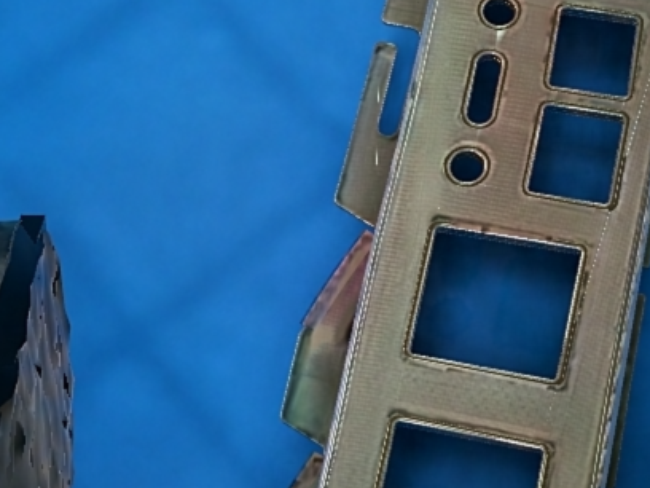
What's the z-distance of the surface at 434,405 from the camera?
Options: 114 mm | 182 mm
182 mm
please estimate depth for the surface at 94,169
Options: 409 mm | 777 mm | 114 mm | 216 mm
216 mm
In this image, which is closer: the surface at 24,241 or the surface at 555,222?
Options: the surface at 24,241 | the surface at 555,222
the surface at 24,241
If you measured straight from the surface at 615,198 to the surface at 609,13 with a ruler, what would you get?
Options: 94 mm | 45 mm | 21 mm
21 mm
